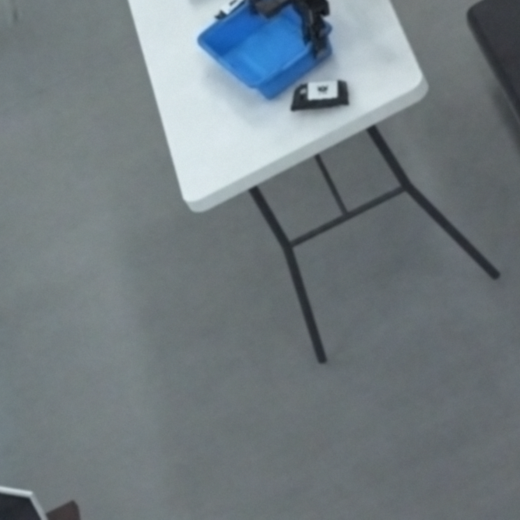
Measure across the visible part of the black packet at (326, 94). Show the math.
True size ≈ 12.5 cm
Endpoints: (292, 98), (348, 92)
Size in pixels = √((348 − 292)² + (98 − 92)²) = 56 px
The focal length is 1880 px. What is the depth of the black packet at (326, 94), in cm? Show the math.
Depth = focal length × true size / size in pixels = 1880 × 12.5 / 56 = 419.6 cm
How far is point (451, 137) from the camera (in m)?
5.115
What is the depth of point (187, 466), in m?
4.699
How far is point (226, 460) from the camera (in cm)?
465.0
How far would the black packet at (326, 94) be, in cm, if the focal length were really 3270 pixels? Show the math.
Depth = focal length × true size / size in pixels = 3270 × 12.5 / 56 = 729.9 cm
